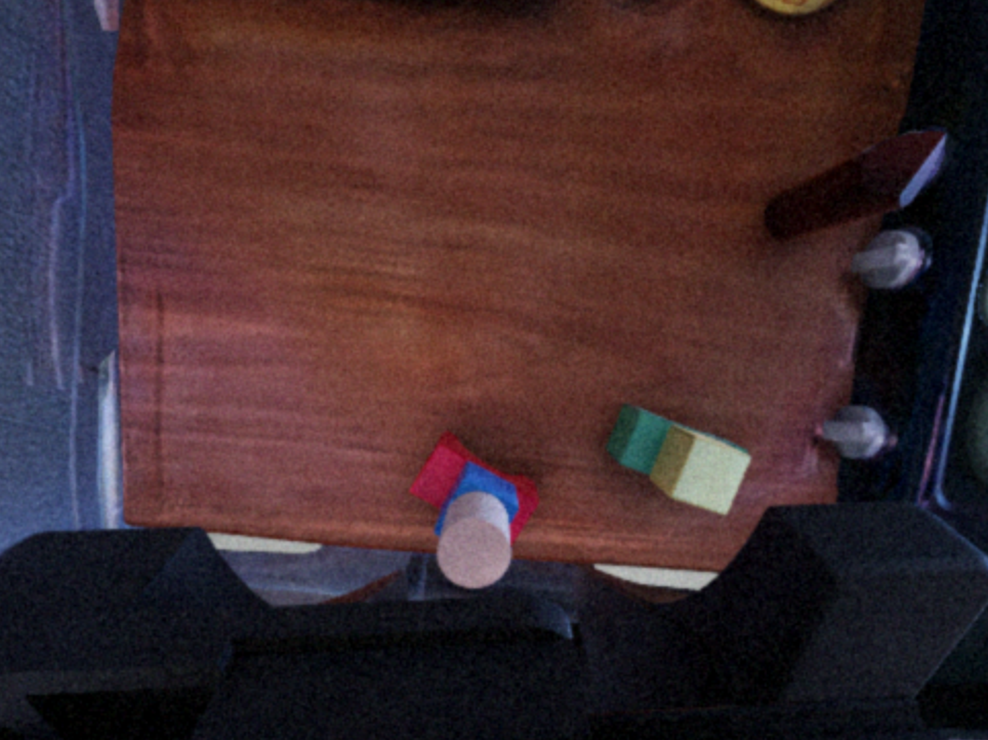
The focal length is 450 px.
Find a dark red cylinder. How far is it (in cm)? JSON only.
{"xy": [810, 212], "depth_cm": 21.3}
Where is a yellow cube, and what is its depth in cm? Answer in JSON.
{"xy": [691, 482], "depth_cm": 20.5}
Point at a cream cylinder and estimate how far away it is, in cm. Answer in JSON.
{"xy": [466, 517], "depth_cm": 17.2}
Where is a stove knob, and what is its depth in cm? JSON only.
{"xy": [902, 253], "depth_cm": 22.2}
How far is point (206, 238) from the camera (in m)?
0.240
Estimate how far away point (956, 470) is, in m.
0.228
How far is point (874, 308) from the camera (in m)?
0.250
